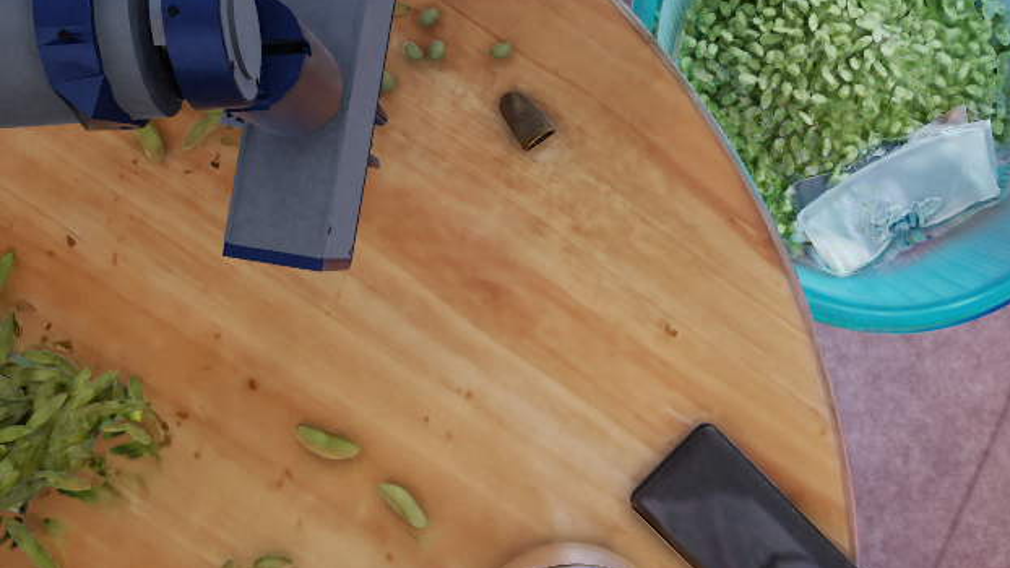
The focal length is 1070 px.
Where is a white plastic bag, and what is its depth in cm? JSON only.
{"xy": [962, 151], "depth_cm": 95.0}
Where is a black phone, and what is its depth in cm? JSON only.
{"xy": [733, 541], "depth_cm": 69.5}
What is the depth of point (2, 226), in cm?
66.0
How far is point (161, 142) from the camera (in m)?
0.665
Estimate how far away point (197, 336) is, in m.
0.672
